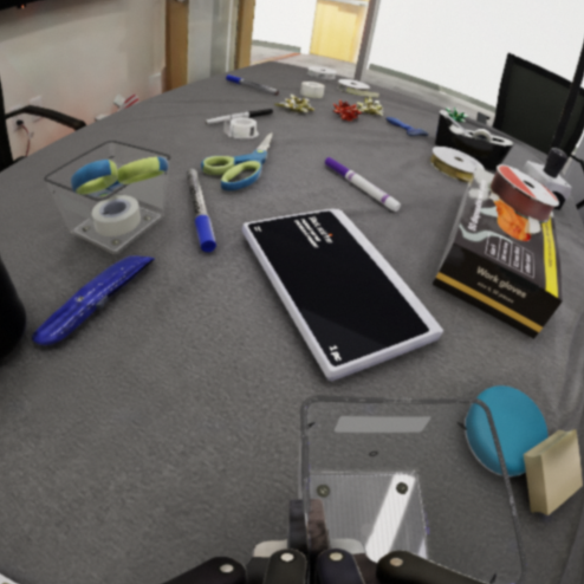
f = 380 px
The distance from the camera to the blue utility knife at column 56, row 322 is 28 cm.
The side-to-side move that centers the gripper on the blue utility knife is 20 cm left.
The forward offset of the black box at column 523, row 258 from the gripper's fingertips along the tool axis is 20 cm.
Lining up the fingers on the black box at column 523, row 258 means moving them 24 cm right and 14 cm up.
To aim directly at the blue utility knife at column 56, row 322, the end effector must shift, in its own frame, up.
